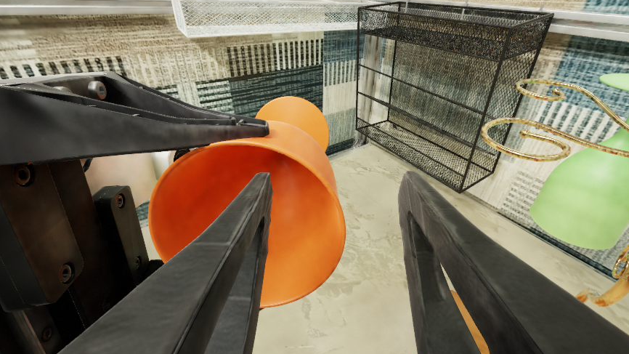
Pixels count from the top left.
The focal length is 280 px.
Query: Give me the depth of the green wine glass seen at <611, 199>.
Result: Roughly 26.0cm
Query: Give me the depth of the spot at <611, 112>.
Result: Roughly 21.5cm
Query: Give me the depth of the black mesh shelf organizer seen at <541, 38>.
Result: Roughly 41.4cm
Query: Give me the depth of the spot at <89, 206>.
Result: Roughly 13.0cm
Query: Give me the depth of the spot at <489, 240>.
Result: Roughly 6.0cm
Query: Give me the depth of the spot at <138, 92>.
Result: Roughly 12.1cm
